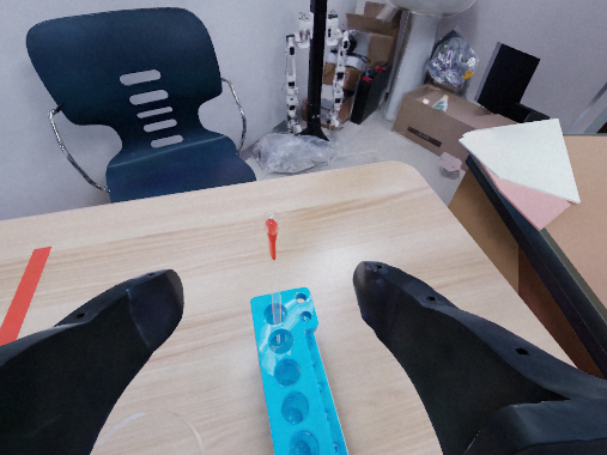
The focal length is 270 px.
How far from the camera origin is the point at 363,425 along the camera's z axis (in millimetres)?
225

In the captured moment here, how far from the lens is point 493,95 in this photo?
5.090 ft

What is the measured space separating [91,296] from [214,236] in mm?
148

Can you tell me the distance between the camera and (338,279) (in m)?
0.319

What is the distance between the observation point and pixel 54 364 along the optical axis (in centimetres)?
6.3

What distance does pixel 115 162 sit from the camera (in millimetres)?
941

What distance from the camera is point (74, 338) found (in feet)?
0.223

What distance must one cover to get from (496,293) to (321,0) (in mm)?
1502

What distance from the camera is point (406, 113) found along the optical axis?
72.68 inches

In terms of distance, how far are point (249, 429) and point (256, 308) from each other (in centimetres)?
10.6

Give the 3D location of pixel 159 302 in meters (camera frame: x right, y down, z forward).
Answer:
(-0.051, 0.027, 0.095)

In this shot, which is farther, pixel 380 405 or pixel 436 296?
pixel 380 405

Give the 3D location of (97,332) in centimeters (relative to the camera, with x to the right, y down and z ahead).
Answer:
(-5.8, 3.0, 7.5)

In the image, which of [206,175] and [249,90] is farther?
[249,90]

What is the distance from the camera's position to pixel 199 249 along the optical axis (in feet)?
1.122

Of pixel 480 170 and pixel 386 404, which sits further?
pixel 480 170

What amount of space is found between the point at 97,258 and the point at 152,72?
3.291 feet
